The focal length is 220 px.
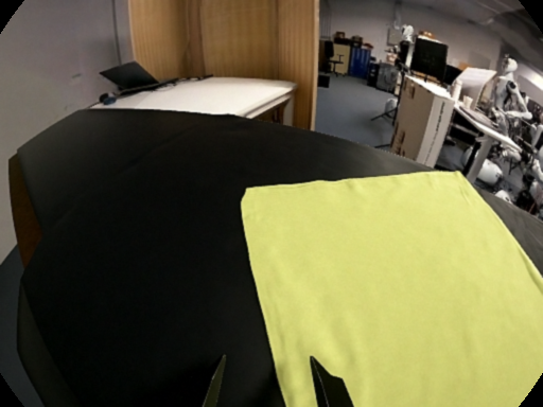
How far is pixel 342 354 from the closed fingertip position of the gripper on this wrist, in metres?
0.070

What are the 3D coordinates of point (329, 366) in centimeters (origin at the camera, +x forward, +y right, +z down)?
(13.9, 4.6, 13.1)

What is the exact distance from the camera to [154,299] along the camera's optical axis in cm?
18.4

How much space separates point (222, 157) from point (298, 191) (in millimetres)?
161

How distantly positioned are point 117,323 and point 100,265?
0.280 feet

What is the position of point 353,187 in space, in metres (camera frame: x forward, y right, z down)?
(0.316, 0.124, -0.025)

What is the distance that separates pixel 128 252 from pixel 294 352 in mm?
213

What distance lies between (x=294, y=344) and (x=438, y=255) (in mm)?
207

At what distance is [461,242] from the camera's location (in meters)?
0.231

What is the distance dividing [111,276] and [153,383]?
13.1cm

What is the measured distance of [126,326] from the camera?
15.7cm

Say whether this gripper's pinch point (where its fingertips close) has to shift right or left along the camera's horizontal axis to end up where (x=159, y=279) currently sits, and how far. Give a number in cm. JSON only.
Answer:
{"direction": "left", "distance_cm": 11.5}

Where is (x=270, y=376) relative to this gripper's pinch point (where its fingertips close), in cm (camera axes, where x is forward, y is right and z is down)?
(1.4, 0.2, 3.3)

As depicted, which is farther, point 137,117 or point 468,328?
point 137,117

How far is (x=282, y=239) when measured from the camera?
0.245 meters

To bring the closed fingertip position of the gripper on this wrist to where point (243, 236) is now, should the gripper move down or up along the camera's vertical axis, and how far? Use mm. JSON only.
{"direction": "up", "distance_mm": 66}

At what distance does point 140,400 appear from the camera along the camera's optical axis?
0.107 meters

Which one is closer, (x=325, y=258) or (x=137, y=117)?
(x=325, y=258)

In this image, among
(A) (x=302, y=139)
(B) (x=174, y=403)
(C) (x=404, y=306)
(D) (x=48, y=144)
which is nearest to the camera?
(B) (x=174, y=403)

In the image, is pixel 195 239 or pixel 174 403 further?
pixel 195 239

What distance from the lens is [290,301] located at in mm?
187

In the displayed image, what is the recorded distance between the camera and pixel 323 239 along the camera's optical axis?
0.245 meters

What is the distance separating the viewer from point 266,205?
28.6 cm

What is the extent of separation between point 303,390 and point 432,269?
193 mm

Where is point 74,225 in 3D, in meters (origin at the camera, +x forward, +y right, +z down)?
(0.249, -0.310, 0.034)

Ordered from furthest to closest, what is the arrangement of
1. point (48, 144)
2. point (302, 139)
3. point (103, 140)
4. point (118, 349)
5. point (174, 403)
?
point (48, 144), point (103, 140), point (302, 139), point (118, 349), point (174, 403)

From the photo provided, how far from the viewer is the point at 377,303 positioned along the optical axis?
182mm
